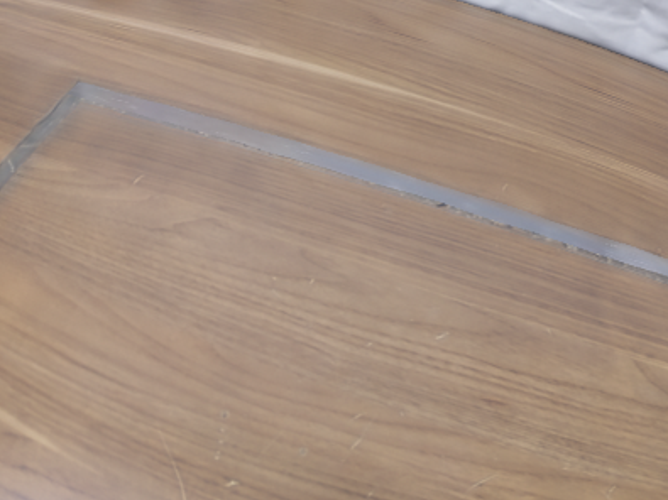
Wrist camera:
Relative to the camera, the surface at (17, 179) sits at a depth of 407 mm.
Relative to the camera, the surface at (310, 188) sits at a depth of 418 mm.
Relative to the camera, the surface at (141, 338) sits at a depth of 343 mm.
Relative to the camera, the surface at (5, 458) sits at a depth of 293 mm.
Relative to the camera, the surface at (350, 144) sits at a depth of 446 mm.
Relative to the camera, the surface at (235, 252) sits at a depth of 383 mm.
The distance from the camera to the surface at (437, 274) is 382 mm.
